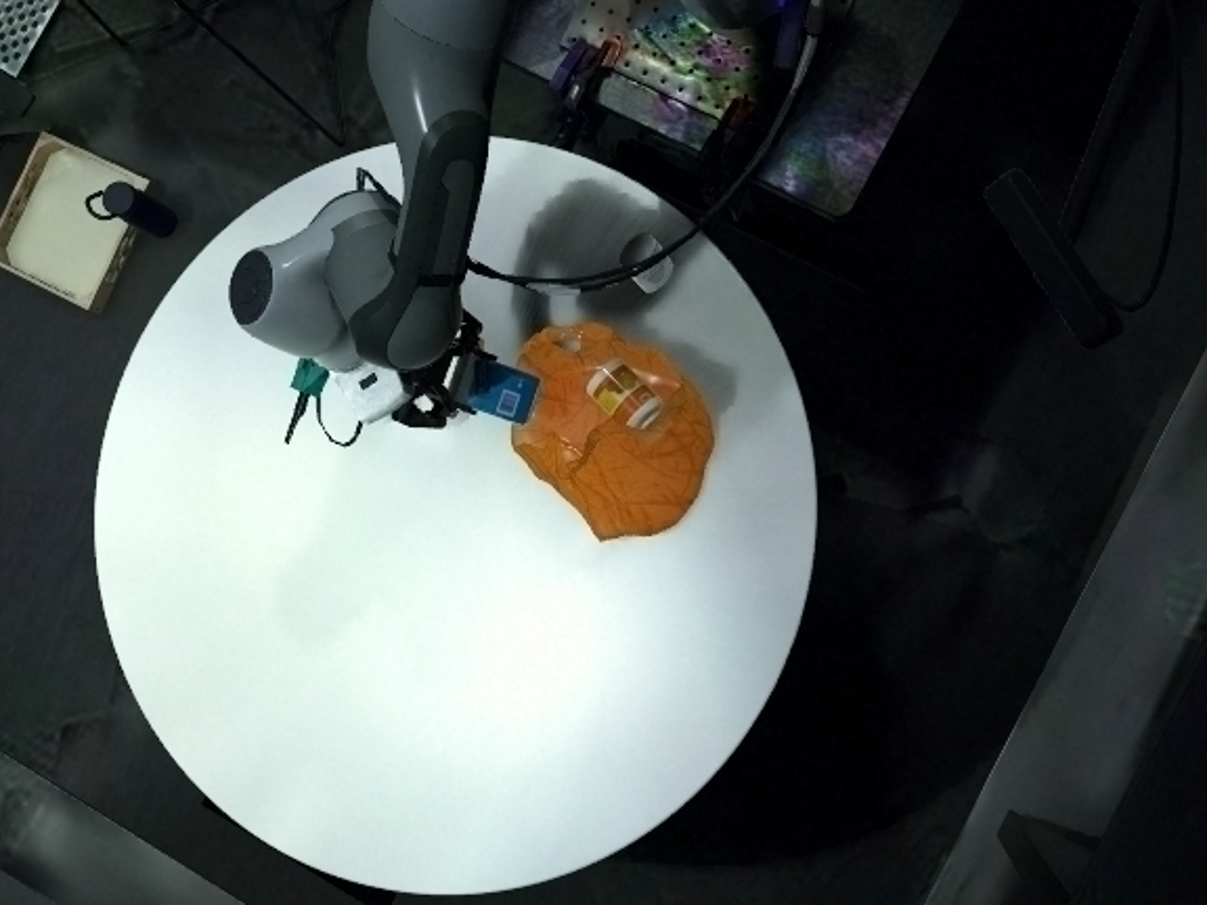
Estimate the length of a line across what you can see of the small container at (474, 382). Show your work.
Actual size: about 9.6 cm
Opposite edges: (452, 375), (535, 402)
Size in pixels = sqrt((535 - 452)^2 + (402 - 375)^2) = 87 px
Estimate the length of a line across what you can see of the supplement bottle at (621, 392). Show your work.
Actual size: about 7.7 cm
Opposite edges: (599, 370), (647, 418)
Size in pixels = sqrt((647 - 599)^2 + (418 - 370)^2) = 68 px
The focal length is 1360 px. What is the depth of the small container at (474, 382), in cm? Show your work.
Distance from the camera = focal length * actual size / size in pixels = 1360 * 9.6 / 87 = 150.1 cm
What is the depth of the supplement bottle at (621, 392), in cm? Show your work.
Distance from the camera = focal length * actual size / size in pixels = 1360 * 7.7 / 68 = 154.0 cm
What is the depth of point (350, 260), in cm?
119.4
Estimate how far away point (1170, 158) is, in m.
2.46
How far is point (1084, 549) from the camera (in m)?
2.44
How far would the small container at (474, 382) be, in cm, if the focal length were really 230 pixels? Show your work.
Distance from the camera = focal length * actual size / size in pixels = 230 * 9.6 / 87 = 25.4 cm
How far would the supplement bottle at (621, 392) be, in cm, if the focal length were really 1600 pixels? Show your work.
Distance from the camera = focal length * actual size / size in pixels = 1600 * 7.7 / 68 = 181.2 cm
